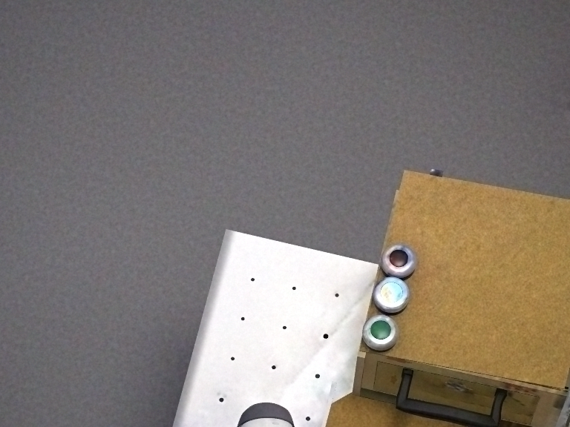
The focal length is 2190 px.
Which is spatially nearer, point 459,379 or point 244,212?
point 459,379

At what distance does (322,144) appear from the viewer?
19.568 feet

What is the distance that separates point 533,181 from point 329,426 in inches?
62.18

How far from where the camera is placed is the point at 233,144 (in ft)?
19.57

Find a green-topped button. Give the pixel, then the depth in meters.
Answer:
(367, 325), 4.374 meters

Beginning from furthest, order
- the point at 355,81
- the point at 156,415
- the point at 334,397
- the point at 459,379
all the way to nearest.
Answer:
the point at 355,81 → the point at 156,415 → the point at 334,397 → the point at 459,379

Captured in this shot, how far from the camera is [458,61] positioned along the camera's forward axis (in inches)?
239.20

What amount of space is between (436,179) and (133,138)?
5.219ft

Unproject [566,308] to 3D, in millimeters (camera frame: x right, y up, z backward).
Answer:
(571, -193, -4439)

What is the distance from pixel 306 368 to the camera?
481.8 centimetres

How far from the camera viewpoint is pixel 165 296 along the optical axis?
18.925ft

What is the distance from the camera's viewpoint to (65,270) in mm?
5800

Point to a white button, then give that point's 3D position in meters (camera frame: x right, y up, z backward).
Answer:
(392, 310), at (0.215, -0.196, -4.398)

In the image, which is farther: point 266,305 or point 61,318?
point 61,318

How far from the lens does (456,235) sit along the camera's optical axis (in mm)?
4506

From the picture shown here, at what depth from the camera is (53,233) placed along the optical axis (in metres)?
5.85

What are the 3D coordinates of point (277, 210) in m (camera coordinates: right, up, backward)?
(-0.021, 0.009, -5.878)

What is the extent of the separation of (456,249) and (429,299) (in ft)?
0.41

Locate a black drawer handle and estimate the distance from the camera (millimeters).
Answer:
(451,399), 4518 millimeters

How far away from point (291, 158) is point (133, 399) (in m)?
0.81
